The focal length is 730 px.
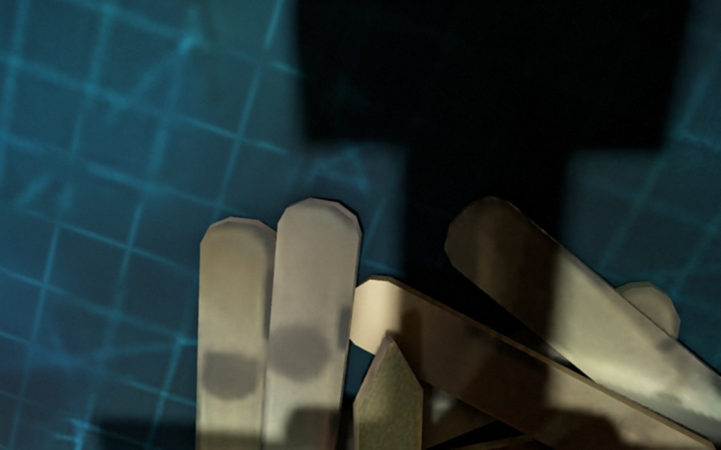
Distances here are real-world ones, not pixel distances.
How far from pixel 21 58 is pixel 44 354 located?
0.044 meters

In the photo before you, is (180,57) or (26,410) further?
(26,410)

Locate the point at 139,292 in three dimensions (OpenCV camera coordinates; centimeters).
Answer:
(-3.2, 1.0, 10.5)

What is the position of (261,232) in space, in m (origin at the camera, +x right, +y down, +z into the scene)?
(-0.013, 0.001, 0.098)

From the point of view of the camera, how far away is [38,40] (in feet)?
0.304

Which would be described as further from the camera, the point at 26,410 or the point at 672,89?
the point at 26,410

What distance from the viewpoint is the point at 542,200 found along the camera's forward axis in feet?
0.315

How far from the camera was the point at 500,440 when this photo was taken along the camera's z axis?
0.108 metres

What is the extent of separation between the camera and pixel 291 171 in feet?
0.318

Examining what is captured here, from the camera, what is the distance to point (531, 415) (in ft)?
0.328

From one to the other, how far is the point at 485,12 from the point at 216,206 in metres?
0.043

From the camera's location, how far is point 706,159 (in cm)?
9.3

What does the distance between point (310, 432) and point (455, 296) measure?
0.095ft

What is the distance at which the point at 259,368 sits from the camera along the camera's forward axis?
105mm

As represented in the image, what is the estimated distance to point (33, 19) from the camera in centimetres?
9.2

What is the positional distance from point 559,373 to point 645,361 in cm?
1.1
